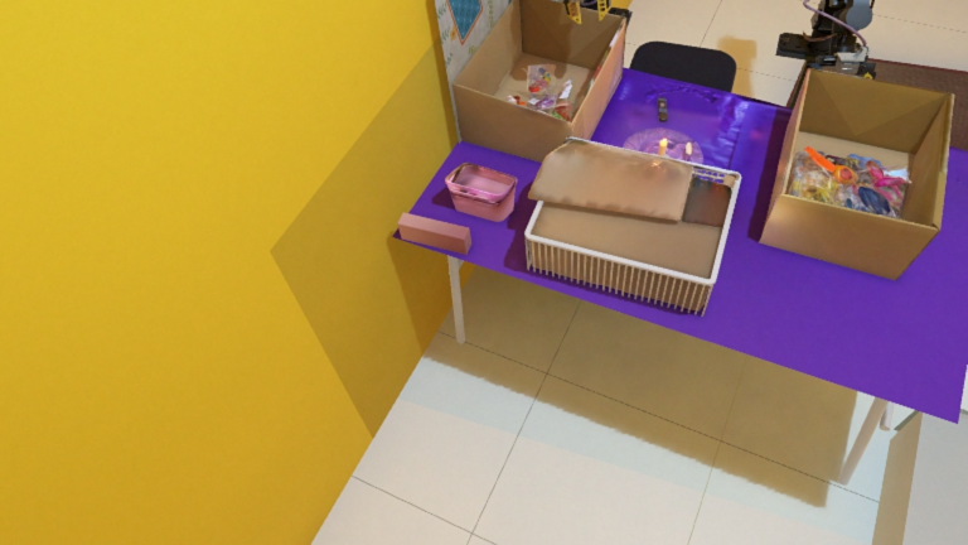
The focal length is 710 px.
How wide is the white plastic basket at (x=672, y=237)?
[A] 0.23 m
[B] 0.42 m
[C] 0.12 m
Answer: B
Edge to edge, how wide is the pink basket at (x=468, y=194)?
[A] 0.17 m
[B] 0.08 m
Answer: A
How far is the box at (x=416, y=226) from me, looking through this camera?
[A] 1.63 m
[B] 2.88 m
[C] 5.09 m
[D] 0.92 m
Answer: A
